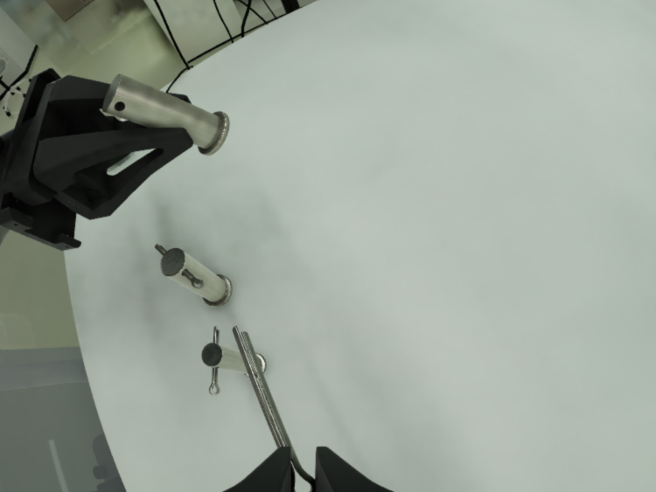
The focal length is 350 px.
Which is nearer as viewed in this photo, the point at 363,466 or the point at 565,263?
the point at 363,466

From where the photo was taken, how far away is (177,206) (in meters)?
0.308

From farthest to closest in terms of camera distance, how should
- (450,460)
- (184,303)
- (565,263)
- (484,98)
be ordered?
(484,98) → (184,303) → (565,263) → (450,460)

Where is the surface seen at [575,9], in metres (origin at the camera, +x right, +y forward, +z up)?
(0.358, 0.338, 0.337)

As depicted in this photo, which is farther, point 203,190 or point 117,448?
point 203,190

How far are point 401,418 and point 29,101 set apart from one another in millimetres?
299

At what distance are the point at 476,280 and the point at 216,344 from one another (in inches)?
6.84

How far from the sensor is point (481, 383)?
0.202 metres

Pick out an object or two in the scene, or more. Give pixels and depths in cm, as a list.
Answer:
- silver cotter pin (262, 401): 8.7 cm
- wide silver metal pin (124, 100): 13.0 cm

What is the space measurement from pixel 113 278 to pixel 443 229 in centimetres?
29.3

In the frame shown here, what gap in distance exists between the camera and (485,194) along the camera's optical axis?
25.5cm

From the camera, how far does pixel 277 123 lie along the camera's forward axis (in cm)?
32.4

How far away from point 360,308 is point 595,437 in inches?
7.72

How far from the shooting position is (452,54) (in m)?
0.325

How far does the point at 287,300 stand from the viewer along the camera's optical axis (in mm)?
251

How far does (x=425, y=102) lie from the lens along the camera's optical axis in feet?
0.991

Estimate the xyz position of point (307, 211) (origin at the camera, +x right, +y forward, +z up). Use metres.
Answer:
(-0.016, 0.278, 0.028)

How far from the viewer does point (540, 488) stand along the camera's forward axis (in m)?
0.163
